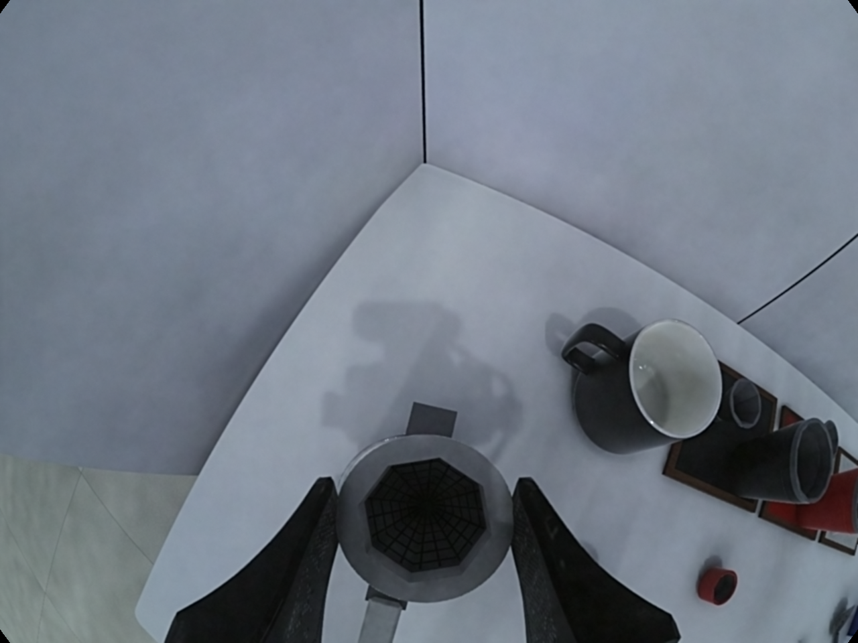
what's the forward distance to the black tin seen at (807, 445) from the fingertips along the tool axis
1.8 inches.
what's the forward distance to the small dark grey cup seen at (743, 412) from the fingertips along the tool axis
3.6 inches.
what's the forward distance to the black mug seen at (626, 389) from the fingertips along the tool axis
3.5 inches.
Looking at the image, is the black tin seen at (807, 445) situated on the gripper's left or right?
Right.
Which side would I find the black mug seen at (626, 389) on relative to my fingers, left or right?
Right.
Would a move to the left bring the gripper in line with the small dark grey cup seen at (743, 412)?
No.
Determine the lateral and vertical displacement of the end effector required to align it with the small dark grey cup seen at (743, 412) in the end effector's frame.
Right: 10.6 inches; down: 2.3 inches.
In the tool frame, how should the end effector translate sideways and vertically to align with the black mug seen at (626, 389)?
Right: 4.9 inches; down: 0.8 inches.
